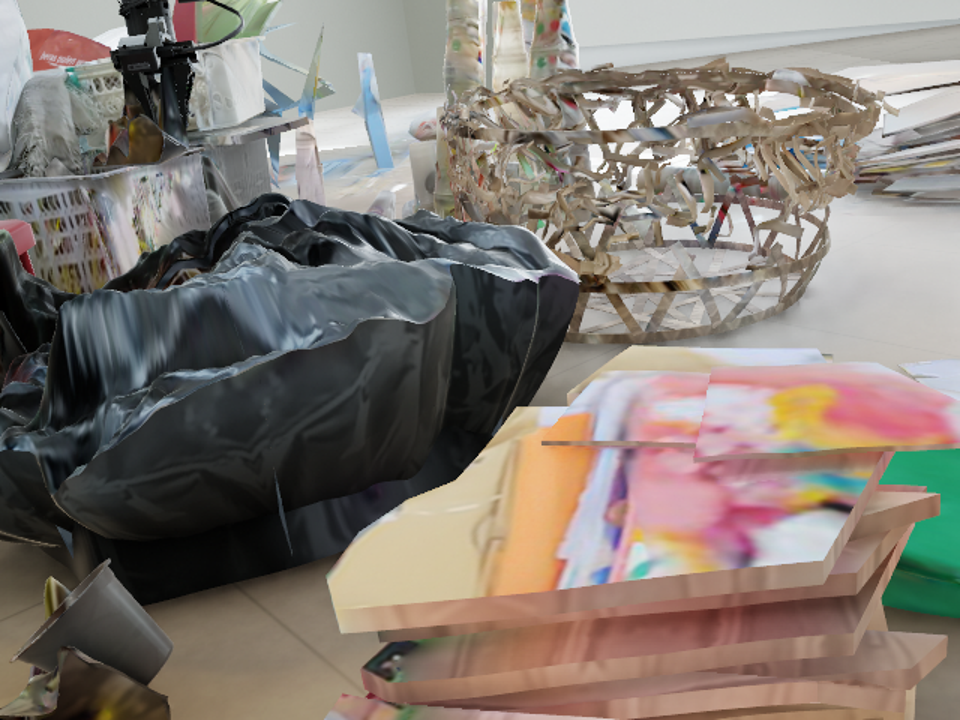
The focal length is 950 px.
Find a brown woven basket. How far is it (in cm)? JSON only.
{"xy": [707, 123], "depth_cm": 109.2}
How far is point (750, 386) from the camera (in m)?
0.552
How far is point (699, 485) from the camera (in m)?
0.478
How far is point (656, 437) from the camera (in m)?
0.522
